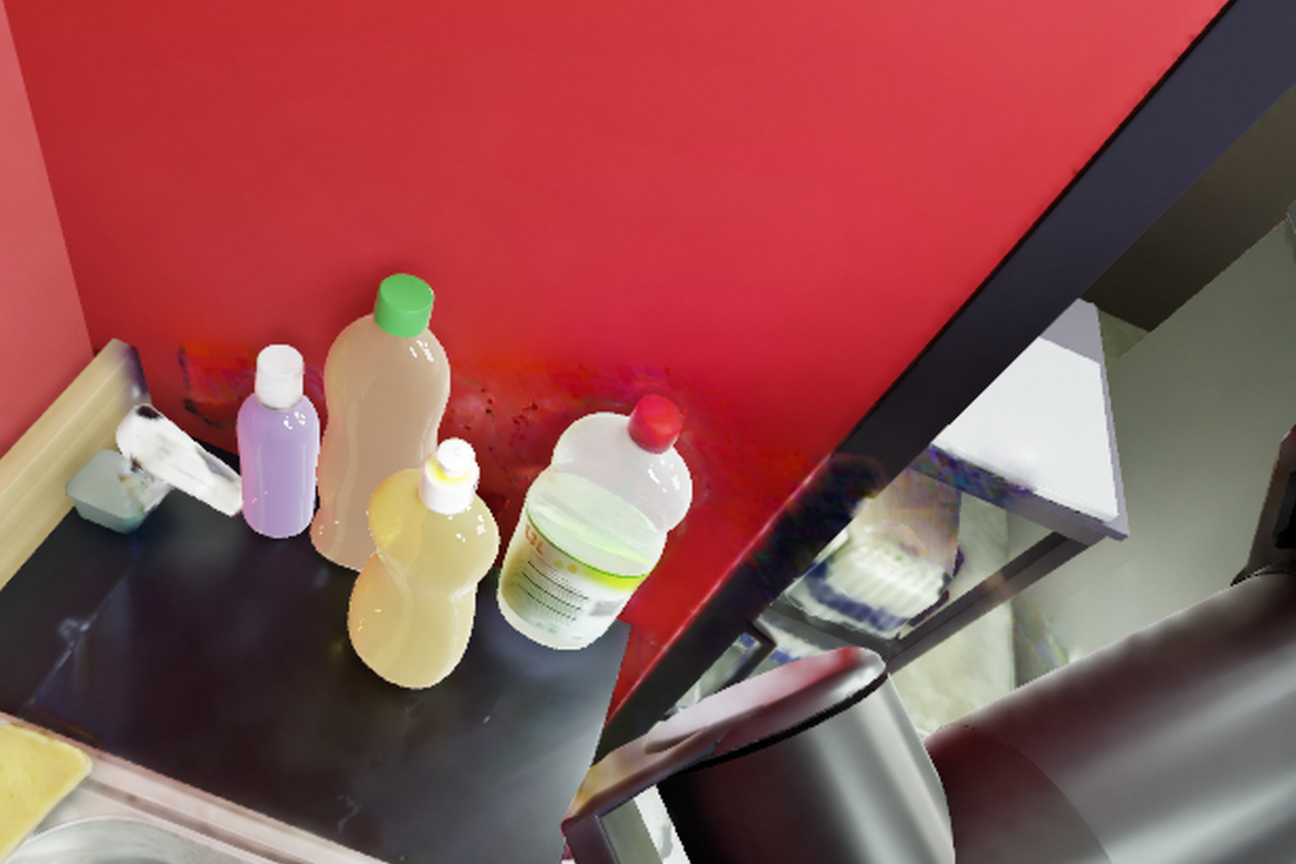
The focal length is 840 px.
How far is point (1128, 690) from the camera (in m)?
0.242
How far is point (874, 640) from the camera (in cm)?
162.6
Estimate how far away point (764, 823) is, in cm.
21.7
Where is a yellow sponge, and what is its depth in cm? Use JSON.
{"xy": [13, 766], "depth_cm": 52.2}
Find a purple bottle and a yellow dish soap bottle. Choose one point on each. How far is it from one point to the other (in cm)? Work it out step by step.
Purple bottle: at (282, 471), depth ≈ 60.9 cm
Yellow dish soap bottle: at (442, 564), depth ≈ 49.5 cm
Offset in the image plane ≈ 14.6 cm
Depth offset = 60.9 - 49.5 = 11.4 cm
Total distance = √(offset in the image plane² + depth offset²) = √(14.6² + 11.4²) = 18.5 cm
